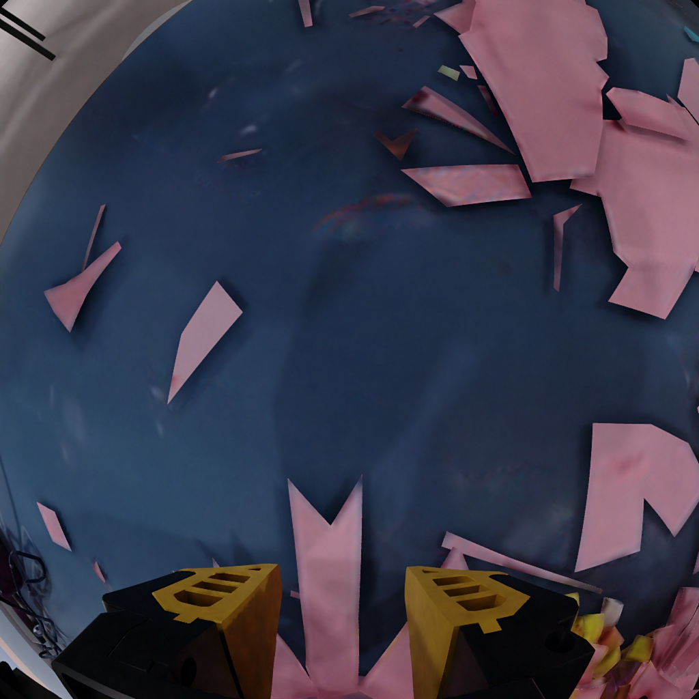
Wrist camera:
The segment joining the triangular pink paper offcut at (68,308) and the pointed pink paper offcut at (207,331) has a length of 8 cm.
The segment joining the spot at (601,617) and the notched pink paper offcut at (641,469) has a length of 7 cm.
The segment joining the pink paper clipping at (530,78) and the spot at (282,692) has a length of 27 cm.
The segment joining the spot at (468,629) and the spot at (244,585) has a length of 6 cm.
